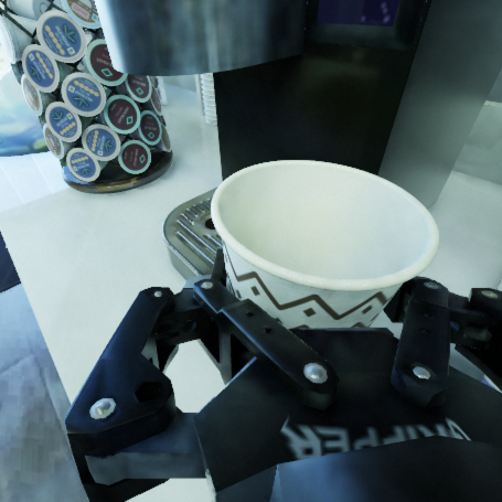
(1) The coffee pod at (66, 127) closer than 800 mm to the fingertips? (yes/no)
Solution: yes
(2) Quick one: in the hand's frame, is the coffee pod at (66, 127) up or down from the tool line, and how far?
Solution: 71 mm up
